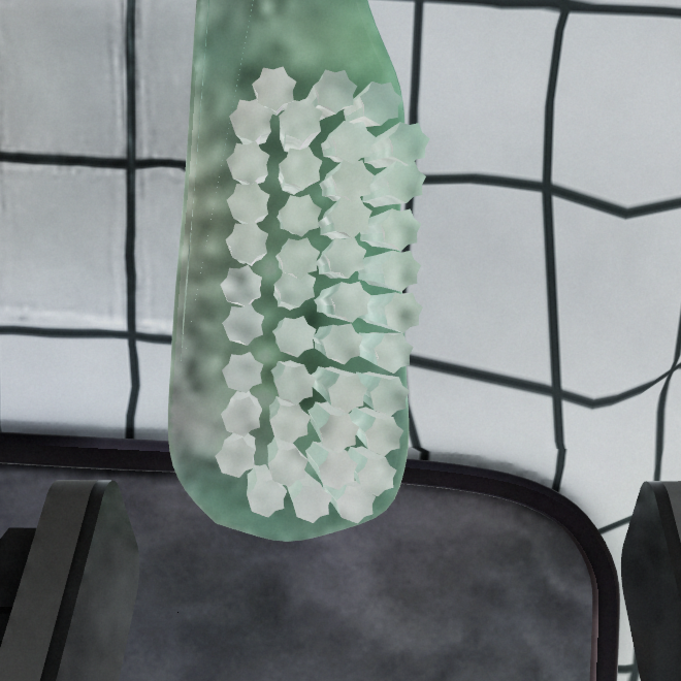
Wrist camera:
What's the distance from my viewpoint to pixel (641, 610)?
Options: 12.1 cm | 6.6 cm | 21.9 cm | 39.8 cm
12.1 cm
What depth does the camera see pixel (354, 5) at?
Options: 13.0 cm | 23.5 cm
13.0 cm
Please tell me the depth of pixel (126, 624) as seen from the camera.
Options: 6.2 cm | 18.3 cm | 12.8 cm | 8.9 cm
12.8 cm
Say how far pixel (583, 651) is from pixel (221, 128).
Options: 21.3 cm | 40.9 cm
21.3 cm
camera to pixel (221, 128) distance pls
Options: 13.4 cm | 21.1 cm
13.4 cm
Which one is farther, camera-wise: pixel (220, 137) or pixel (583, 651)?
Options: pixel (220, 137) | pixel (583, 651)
pixel (583, 651)
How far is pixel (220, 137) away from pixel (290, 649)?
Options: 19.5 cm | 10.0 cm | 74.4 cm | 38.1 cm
19.5 cm
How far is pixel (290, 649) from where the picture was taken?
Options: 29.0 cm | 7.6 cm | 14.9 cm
29.0 cm
